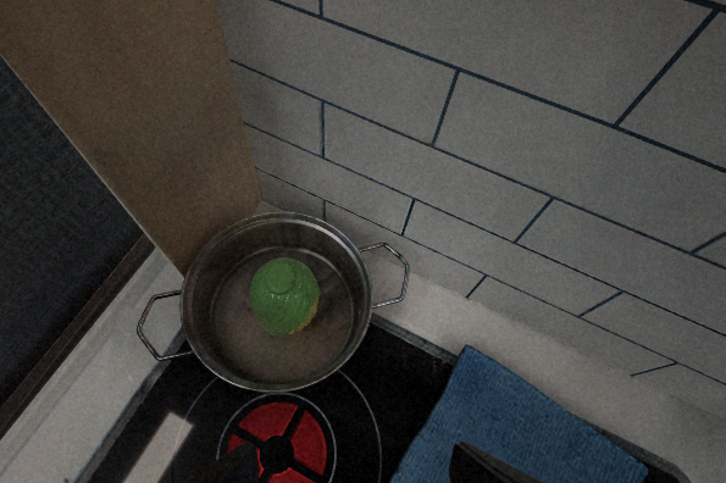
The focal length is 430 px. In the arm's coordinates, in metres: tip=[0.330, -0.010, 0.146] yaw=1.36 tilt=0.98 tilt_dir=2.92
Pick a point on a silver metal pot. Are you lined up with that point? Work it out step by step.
Silver metal pot: pixel (231, 270)
Spot straight below the gripper: (340, 457)
Offset right in the image ≈ -0.065 m
Offset up in the image ≈ 0.104 m
Image right, in the arm's axes = (cos(yaw), sin(yaw)) = (cos(1.36), sin(1.36)) = (0.209, 0.978)
Image up, in the arm's axes = (-sin(yaw), cos(yaw)) = (-0.978, 0.209)
Move = offset right × image right + offset up × image up = -0.065 × (0.209, 0.978) + 0.104 × (-0.978, 0.209) = (-0.115, -0.042) m
Goal = tip + move = (0.330, -0.010) + (-0.115, -0.042) = (0.215, -0.052) m
Distance to move = √((-0.115)² + (-0.042)²) = 0.122 m
Lined up (within 0.02 m)? 0.122 ≥ 0.02, so no
